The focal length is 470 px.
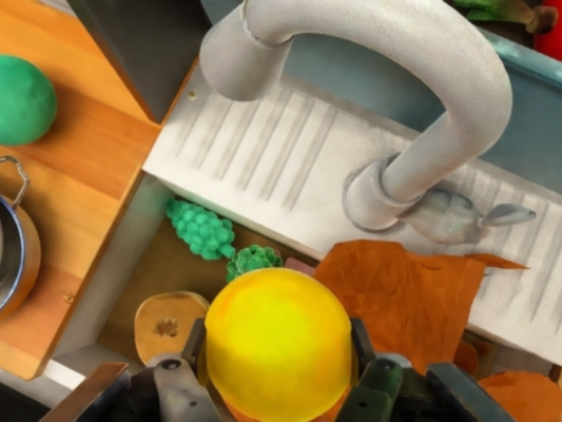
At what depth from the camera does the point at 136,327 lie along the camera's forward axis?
1.156 ft

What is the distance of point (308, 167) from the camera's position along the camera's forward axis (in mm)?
339

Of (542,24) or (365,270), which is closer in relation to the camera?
(542,24)

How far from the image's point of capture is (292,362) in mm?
169

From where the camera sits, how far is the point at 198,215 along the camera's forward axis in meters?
0.41

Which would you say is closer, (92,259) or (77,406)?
(77,406)

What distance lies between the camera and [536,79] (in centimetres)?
17.1

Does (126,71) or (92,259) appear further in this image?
(92,259)

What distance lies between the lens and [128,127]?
343mm

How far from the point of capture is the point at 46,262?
329 millimetres

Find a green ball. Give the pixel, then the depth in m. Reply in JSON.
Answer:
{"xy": [13, 101], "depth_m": 0.292}

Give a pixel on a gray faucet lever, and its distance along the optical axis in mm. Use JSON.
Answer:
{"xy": [462, 224], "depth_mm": 269}

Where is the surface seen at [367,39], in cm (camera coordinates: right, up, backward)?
(2.4, 4.7, -12.8)

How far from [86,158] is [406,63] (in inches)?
10.80

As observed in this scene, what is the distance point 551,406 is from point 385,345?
11.4cm

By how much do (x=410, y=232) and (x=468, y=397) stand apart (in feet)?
0.66

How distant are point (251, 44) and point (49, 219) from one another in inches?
9.36

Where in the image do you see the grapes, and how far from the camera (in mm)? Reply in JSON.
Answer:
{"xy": [195, 227], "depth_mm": 401}

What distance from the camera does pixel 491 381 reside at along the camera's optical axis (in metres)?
0.31

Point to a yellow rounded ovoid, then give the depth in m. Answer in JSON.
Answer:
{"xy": [282, 331], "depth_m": 0.171}

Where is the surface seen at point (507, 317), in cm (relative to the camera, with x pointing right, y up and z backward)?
(15.7, -7.3, -32.3)
